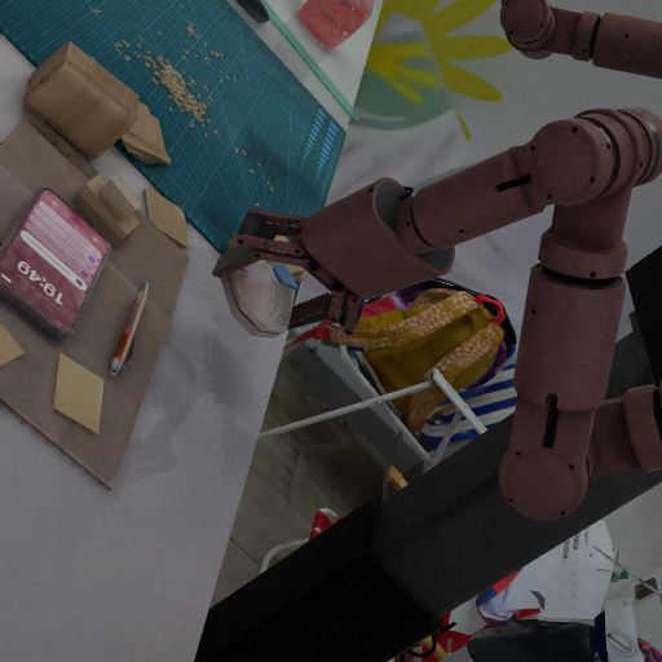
The image puts the point at column 119, row 74 at a depth of 119.5 cm.
Between the yellow backpack at column 445, row 321 and the phone at column 61, row 252, the more distant from the lens is the yellow backpack.
Going straight from the yellow backpack at column 445, row 321 to the small tan card at column 80, row 388 covers 218.8 cm.
The z-distance from the camera to the point at column 263, row 148 is 138.9 cm.
A string stretched from the phone at column 61, row 252 to the point at column 263, row 148 would measure 53.9 cm.
The small tan card at column 80, row 388 sits 81.7 cm from the camera.
The depth of the point at column 21, row 632 is 64.9 cm.
The distance from the camera to the point at column 210, row 378 is 97.6 cm.
